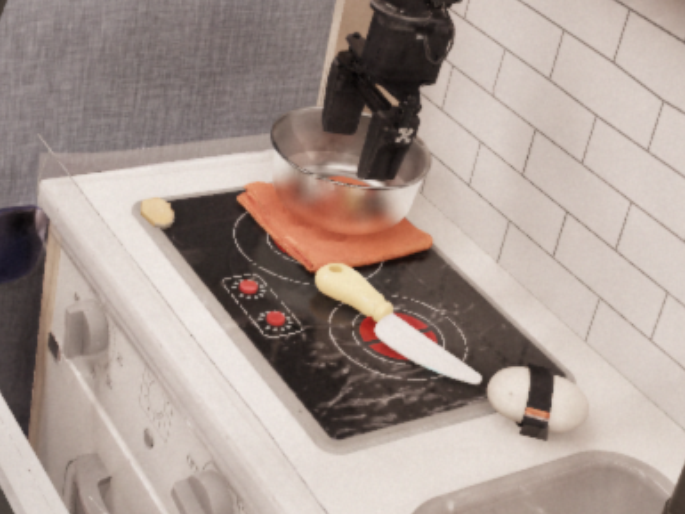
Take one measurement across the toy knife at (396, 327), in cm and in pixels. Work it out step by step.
Real span ≈ 12.2 cm
Endpoints: (321, 266), (460, 380)
Span in the image = √((460 - 321)² + (380 - 266)²) = 180 px
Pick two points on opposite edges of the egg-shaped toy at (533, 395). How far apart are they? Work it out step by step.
Real span ≈ 5.2 cm
Endpoints: (506, 368), (569, 431)
Span in the image = √((569 - 506)² + (431 - 368)²) = 89 px
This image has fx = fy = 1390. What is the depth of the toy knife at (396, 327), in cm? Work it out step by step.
Distance = focal length × real span / span in the image = 1390 × 12.2 / 180 = 94.2 cm
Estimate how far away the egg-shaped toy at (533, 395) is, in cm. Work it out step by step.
Distance = focal length × real span / span in the image = 1390 × 5.2 / 89 = 81.2 cm
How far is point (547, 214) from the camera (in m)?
0.95
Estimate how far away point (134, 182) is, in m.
1.01
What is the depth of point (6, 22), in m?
1.01
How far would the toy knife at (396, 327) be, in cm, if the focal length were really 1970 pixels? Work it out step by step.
Distance = focal length × real span / span in the image = 1970 × 12.2 / 180 = 133.5 cm
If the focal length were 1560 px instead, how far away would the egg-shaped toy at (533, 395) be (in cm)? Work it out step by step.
Distance = focal length × real span / span in the image = 1560 × 5.2 / 89 = 91.1 cm
